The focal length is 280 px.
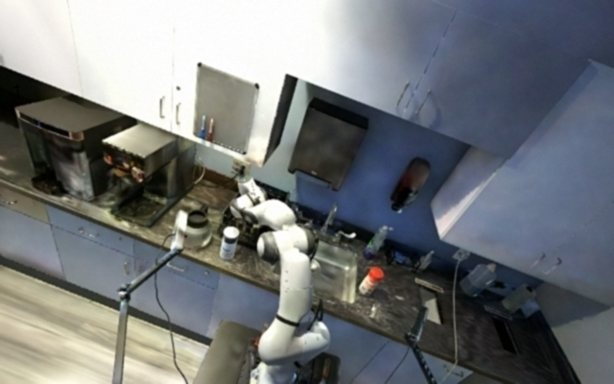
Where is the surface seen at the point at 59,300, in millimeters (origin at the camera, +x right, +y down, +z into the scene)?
(-1639, 722, 1848)

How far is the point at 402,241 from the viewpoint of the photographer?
1862mm

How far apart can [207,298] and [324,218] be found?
0.860m

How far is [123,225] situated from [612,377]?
2476 millimetres

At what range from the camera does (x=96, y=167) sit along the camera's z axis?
4.769 ft

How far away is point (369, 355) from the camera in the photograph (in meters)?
1.565

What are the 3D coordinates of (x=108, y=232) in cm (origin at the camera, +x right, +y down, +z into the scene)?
(-105.5, 21.7, 148.4)

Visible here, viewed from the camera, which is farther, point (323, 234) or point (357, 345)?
point (323, 234)

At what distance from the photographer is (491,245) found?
1.350 metres

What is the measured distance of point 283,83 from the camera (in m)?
1.168

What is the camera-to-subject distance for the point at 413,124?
145.2 centimetres

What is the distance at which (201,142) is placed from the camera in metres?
1.407

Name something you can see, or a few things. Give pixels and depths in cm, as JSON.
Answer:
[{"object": "cabinet", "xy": [283, 116], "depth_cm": 145.6}, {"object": "wall cupboard door", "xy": [248, 70], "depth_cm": 117.0}, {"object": "coffee machine", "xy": [141, 156], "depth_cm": 122.2}]

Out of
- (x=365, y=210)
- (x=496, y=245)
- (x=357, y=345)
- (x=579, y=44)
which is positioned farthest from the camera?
(x=365, y=210)

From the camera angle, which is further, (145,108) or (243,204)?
(145,108)

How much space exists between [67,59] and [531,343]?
2.915 m

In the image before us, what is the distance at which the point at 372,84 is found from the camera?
1.074 m

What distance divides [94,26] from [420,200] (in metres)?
1.838
